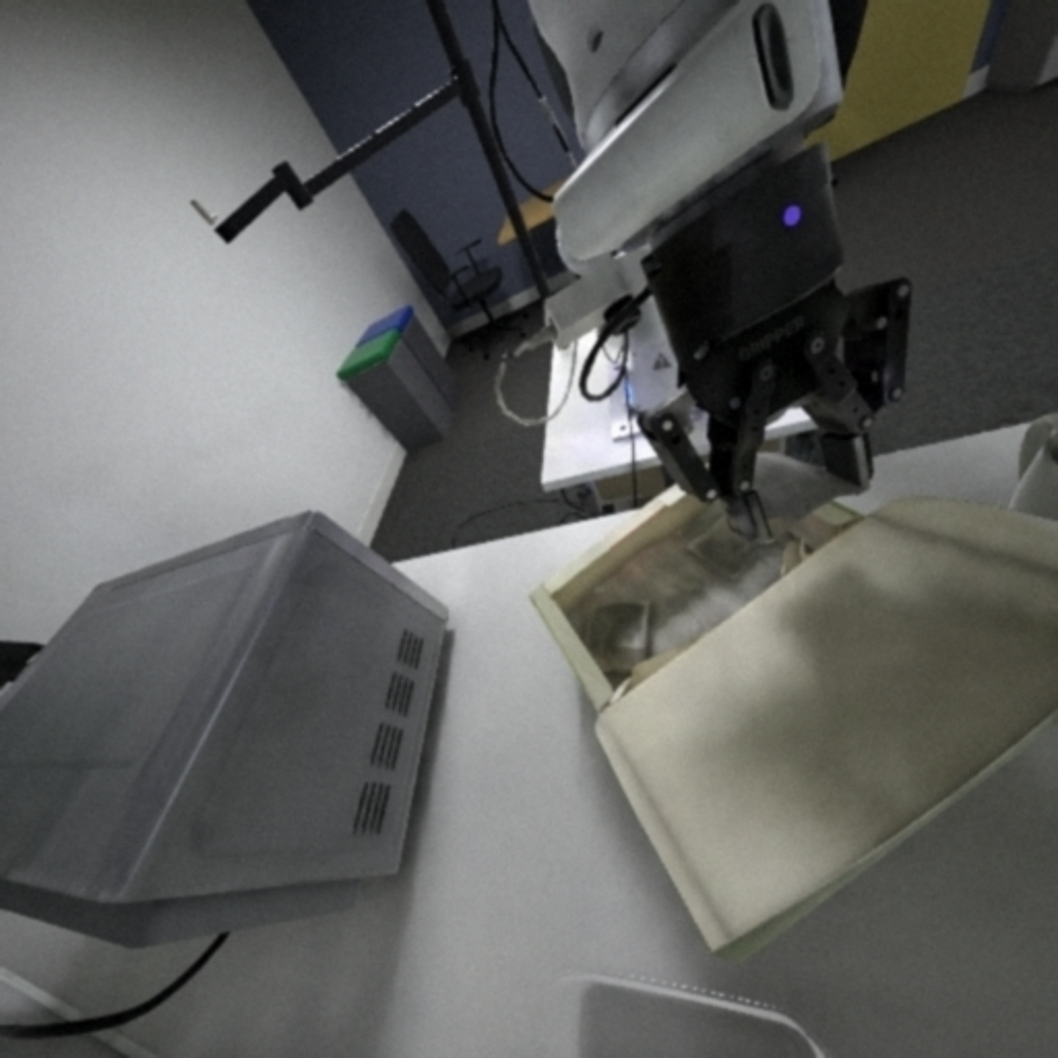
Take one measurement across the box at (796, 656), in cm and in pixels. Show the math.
Physical size: about 27.4 cm
Edges: (622, 788), (995, 506)
Apparent size = sqrt((995 - 622)^2 + (788 - 506)^2) = 468 px
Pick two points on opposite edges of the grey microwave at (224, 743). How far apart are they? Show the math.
Physical size: about 32.6 cm
Edges: (224, 539), (224, 931)
Apparent size = 931 - 539 = 392 px
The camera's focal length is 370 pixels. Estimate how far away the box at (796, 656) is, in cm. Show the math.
Distance = focal length * physical size / apparent size = 370 * 27.4 / 468 = 21.7 cm
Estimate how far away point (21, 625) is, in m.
1.105
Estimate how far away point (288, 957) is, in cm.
38.1
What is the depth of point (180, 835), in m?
0.229
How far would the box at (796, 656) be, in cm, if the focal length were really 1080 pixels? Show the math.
Distance = focal length * physical size / apparent size = 1080 * 27.4 / 468 = 63.2 cm
